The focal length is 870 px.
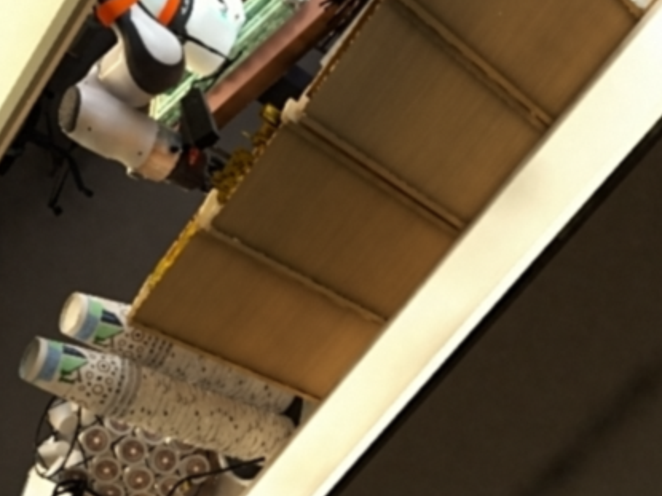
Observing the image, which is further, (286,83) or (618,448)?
(286,83)

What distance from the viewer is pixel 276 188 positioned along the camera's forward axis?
1.041 m

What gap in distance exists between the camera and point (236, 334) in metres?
1.176

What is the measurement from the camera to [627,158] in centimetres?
129.4

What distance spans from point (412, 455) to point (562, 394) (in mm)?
261

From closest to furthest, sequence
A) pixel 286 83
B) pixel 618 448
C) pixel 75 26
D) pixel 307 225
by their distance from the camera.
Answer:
pixel 75 26 → pixel 307 225 → pixel 618 448 → pixel 286 83

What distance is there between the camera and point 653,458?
1572 mm

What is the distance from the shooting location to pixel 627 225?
1.219 meters

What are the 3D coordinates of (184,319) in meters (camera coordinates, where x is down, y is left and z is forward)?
(0.095, 0.192, 1.133)

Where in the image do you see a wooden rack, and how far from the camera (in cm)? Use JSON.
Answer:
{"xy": [413, 134], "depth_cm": 105.1}

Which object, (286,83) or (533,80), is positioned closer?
(533,80)

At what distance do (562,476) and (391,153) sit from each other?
0.753 m

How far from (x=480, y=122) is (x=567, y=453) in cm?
67.3

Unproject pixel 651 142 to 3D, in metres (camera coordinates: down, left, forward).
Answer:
(-0.134, -0.417, 1.162)

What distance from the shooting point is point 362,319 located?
1.240 meters

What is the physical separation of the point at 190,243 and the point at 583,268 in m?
0.551

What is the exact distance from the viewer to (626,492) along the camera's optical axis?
5.259ft

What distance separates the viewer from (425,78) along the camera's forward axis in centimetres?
101.9
